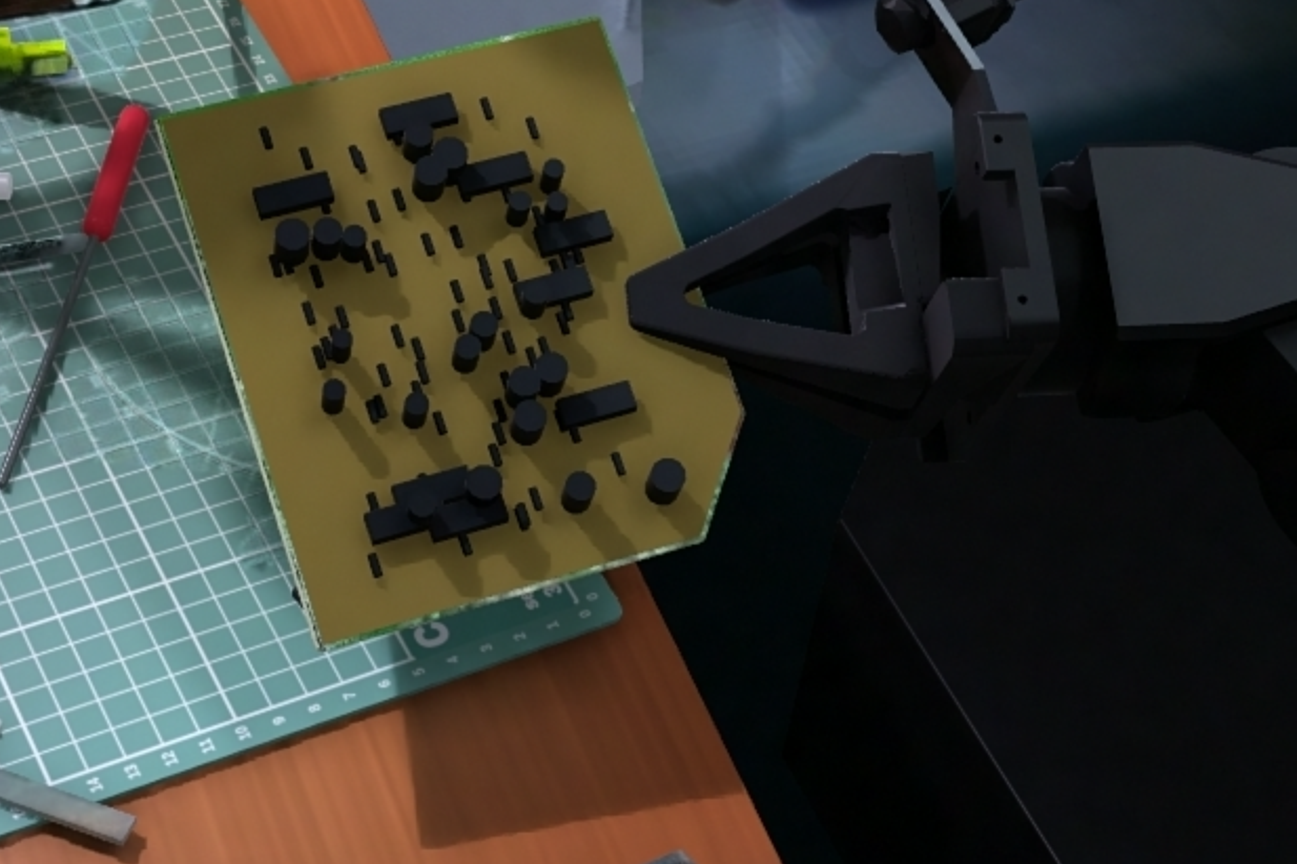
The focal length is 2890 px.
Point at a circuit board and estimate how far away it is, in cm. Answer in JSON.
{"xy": [396, 448], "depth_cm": 73.9}
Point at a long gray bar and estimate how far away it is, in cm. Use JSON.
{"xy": [101, 823], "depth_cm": 71.4}
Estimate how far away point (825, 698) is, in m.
1.568
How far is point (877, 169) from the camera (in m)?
0.770
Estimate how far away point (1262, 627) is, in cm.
148.7
